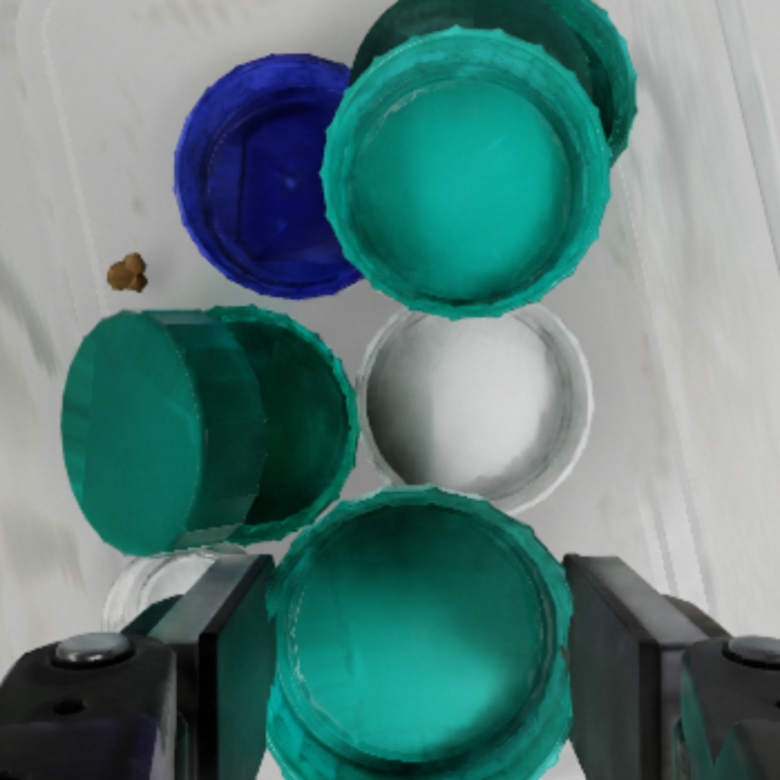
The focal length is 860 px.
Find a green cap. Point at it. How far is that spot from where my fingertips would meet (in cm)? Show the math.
Where the fingertips would meet: at (414, 640), depth ≈ 11.0 cm
Green cap: at (459, 602), depth ≈ 11.2 cm
Forward = object depth - fingertip depth = 11.2 - 11.0 = 0.2 cm
Right of the fingertips ≈ 0.6 cm
Down from the fingertips ≈ -0.4 cm
Straight-line distance = sqrt(forward^2 + right^2 + down^2) = sqrt(0.2^2 + 0.6^2 + (-0.4)^2) = 0.7 cm
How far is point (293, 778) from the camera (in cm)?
10.1
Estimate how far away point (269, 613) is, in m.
0.103
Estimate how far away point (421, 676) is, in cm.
11.2
